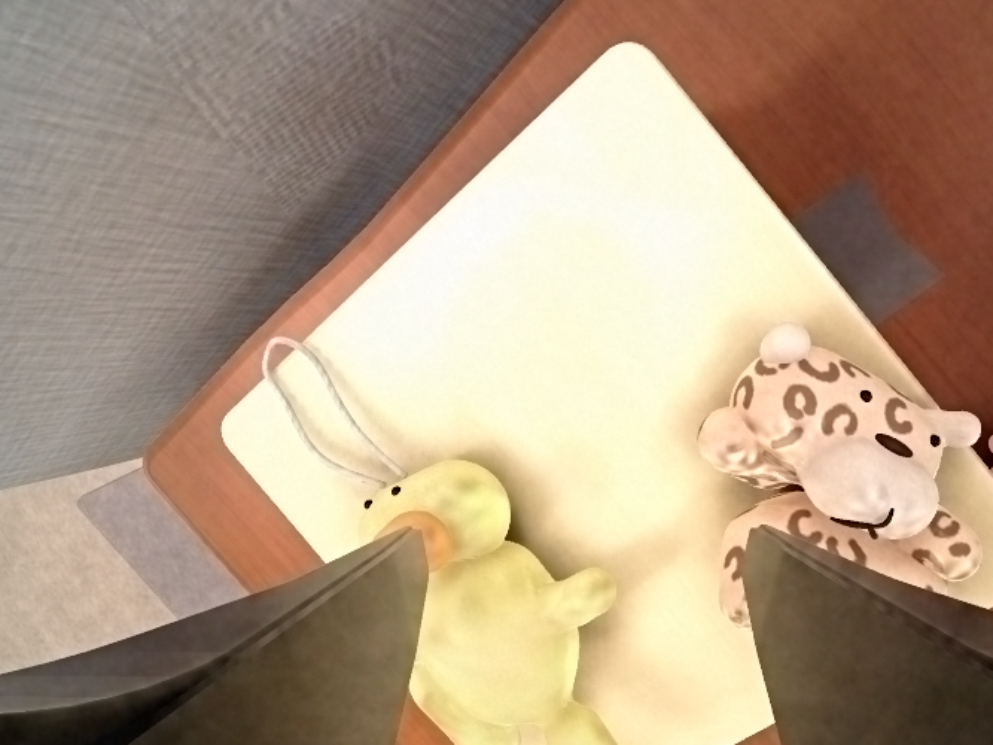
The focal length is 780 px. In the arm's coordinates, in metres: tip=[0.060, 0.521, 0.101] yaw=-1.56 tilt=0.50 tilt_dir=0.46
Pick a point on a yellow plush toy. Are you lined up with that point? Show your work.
Yellow plush toy: pixel (514, 610)
Where the gripper would land: (644, 422)
Error right in the image ≈ -0.024 m
Error up in the image ≈ -0.038 m
Image right, in the arm's axes = (cos(yaw), sin(yaw)) = (cos(-1.56), sin(-1.56)) = (0.011, -1.000)
Image up, in the arm's axes = (-sin(yaw), cos(yaw)) = (1.000, 0.011)
Move = error right × image right + error up × image up = -0.024 × (0.011, -1.000) + (-0.038) × (1.000, 0.011) = (-0.038, 0.024) m
Goal = tip + move = (0.060, 0.521) + (-0.038, 0.024) = (0.022, 0.545) m
Length of the move = √((-0.038)² + 0.024²) = 0.045 m
Lined up (within 0.02 m)? 0.045 ≥ 0.02, so no
